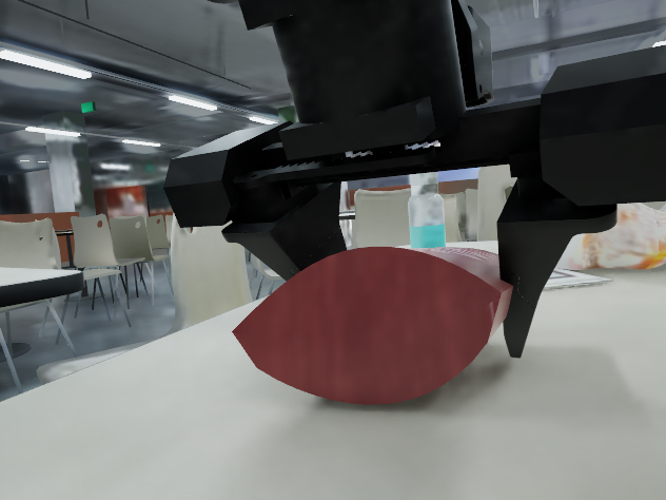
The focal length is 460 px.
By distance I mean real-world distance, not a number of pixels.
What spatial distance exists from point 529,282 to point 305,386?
81mm

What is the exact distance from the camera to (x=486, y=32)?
19.5 cm

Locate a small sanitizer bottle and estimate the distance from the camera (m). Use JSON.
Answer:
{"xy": [432, 215], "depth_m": 0.474}

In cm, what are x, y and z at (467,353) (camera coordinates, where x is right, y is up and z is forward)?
(4.0, -3.1, 13.6)

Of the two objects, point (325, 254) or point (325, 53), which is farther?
point (325, 254)

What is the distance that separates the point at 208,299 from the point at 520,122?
133.0cm

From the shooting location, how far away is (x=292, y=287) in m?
0.160

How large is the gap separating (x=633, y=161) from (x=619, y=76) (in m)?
0.023

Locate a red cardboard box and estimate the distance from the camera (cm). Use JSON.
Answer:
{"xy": [327, 339], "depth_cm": 15.8}

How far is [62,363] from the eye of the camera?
1.228 m

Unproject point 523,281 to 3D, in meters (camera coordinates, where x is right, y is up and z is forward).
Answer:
(0.059, -0.010, 0.143)

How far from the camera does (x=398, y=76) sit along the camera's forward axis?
0.131 metres

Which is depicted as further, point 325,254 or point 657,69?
point 325,254

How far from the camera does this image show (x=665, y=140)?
0.333 ft

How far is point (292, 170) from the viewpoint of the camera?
0.564ft

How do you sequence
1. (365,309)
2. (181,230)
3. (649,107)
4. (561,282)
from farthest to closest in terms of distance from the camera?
(181,230), (561,282), (365,309), (649,107)

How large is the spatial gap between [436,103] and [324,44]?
0.123ft

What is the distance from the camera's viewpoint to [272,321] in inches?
6.28

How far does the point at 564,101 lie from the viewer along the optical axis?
11.3 cm

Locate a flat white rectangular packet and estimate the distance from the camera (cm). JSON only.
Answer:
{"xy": [571, 276], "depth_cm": 32.3}
